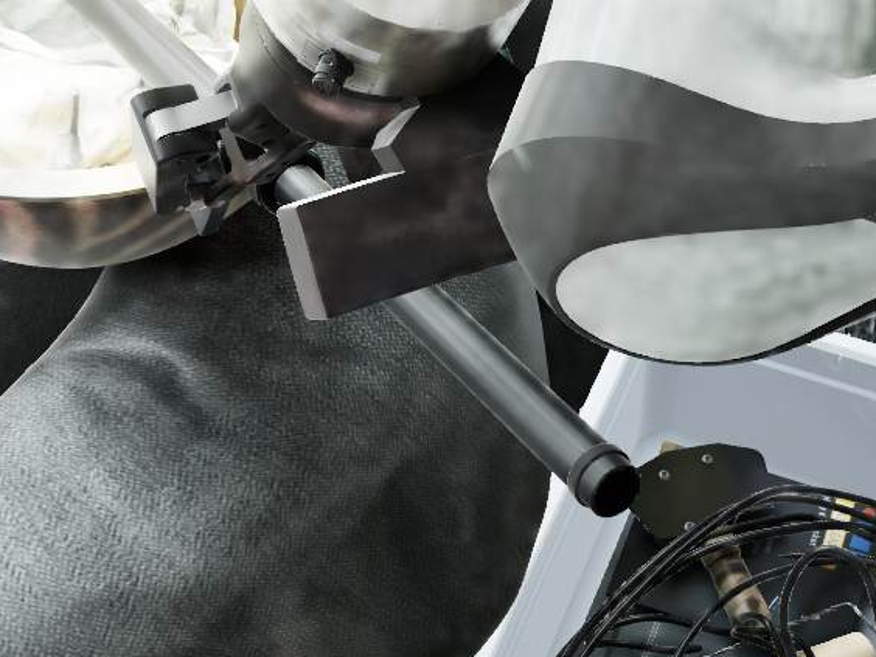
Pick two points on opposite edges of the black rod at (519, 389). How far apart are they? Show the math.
Physical size ≈ 1.9 cm
Edges: (493, 416), (535, 374)
Size in the image = √((535 − 493)² + (416 − 374)²) = 59 px
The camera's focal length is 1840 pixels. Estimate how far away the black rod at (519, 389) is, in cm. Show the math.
Depth = focal length × physical size ÷ size in the image = 1840 × 1.9 ÷ 59 = 59.3 cm
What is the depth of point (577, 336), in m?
1.227
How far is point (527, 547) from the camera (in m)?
0.987
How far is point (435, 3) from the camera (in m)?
0.517
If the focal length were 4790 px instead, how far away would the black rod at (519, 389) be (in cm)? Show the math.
Depth = focal length × physical size ÷ size in the image = 4790 × 1.9 ÷ 59 = 154.3 cm
